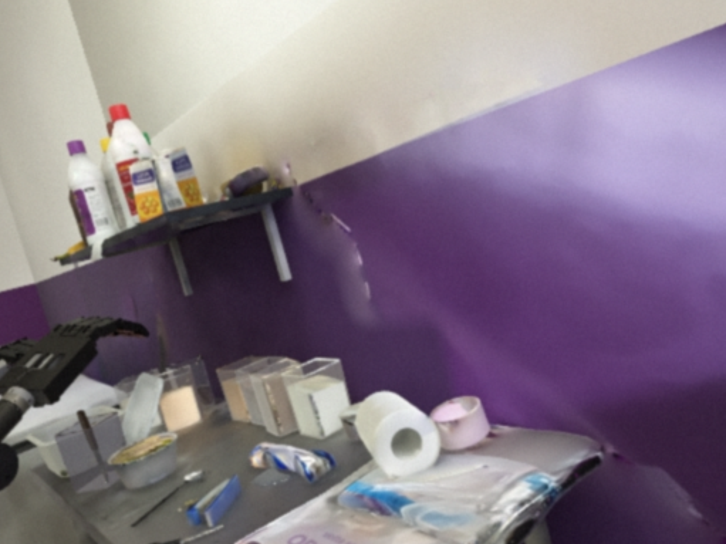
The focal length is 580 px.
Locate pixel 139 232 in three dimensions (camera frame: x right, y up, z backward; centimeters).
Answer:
(-43.0, 7.7, -114.4)

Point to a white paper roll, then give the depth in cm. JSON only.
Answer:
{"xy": [397, 456], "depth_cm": 83.3}

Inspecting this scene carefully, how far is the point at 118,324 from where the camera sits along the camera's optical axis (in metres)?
1.181

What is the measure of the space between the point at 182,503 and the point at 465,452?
517mm

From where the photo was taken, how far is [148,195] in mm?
1156

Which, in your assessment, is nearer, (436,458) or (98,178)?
(436,458)

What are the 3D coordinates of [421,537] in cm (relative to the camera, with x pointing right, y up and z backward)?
(6.9, -30.8, -67.8)

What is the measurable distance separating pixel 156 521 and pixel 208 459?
0.761 ft

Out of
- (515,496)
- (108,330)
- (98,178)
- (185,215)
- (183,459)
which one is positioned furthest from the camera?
(98,178)

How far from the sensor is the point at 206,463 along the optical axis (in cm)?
120.4

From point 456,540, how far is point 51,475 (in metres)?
1.160

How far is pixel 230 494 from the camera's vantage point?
985 mm

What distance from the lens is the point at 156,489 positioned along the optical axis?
114.3cm

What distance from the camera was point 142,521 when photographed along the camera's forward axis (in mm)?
1014

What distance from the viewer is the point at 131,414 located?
1.514m

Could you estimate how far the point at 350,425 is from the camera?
1086 millimetres

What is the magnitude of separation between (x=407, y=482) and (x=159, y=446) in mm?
615
